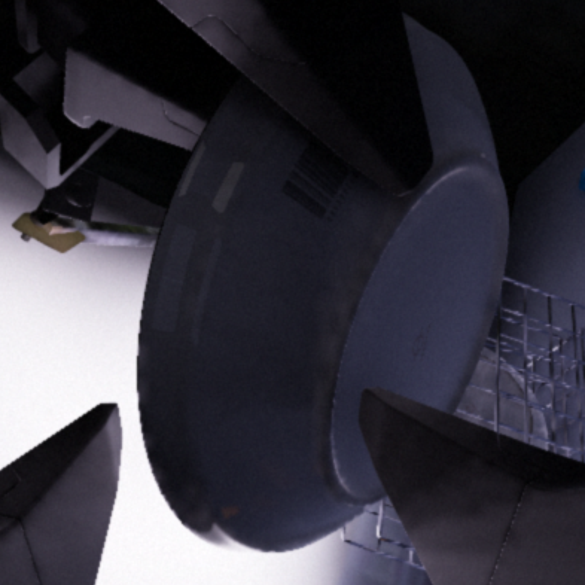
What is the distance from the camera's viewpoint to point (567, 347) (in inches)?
18.73

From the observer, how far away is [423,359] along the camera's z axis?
6.09 inches

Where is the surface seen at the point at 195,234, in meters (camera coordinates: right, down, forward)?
(-0.021, -0.010, 0.097)

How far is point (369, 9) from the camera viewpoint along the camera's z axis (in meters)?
0.097

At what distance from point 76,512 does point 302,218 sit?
7.4 cm

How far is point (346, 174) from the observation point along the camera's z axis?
0.358 feet

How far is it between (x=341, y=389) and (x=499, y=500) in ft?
0.171

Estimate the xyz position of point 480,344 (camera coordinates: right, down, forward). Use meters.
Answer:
(0.072, 0.025, 0.192)

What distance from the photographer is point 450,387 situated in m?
0.184

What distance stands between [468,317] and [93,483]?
0.145 meters

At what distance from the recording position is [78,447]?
0.072 meters

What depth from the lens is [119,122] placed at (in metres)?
0.114

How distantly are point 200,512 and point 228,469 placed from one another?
0.065ft

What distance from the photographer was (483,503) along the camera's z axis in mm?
71

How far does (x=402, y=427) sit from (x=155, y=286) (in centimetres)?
6.0

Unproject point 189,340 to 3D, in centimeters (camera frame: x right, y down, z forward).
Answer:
(-2.3, 1.1, 9.5)

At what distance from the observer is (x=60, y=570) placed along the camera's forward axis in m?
0.058
